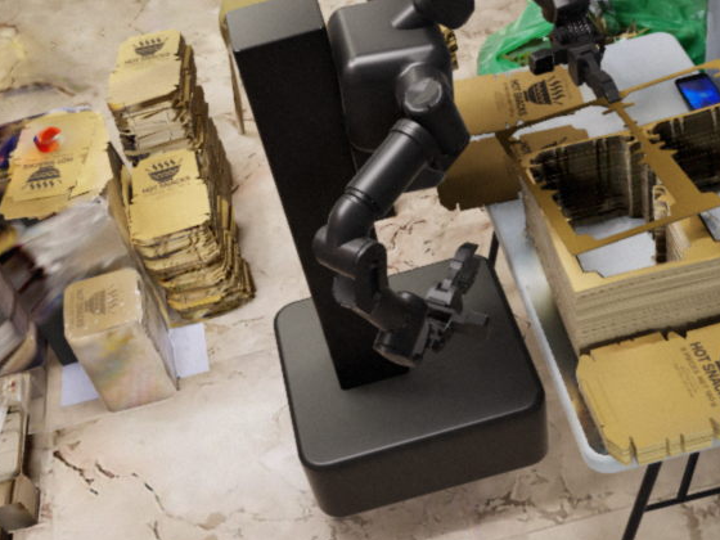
[request] How far is the surface at [418, 356] from me, looking through this camera?
[reply] 2.15 m.
[request] How far is the surface at [415, 468] from me, looking through this camera?
[reply] 2.65 m.
[request] How far is the white sheet seen at [194, 364] from me, looking through this camera?
[reply] 3.33 m.
[request] How far is the surface at [467, 181] from me, looking through this camera?
[reply] 2.56 m.
[request] How far is the surface at [250, 88] from me, looking through this camera?
[reply] 2.08 m.
[request] How far is the surface at [4, 466] from me, looking through this camera?
[reply] 2.99 m.
